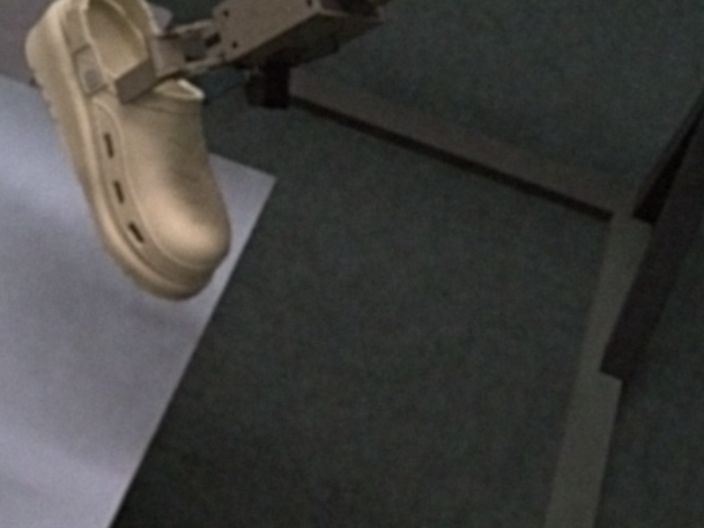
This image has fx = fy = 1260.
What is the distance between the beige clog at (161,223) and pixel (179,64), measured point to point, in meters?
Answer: 0.1 m
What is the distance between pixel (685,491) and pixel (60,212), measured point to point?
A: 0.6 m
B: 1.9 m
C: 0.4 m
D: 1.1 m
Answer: D
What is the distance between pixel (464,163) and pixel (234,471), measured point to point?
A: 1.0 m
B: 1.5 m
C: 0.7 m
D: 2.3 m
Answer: C
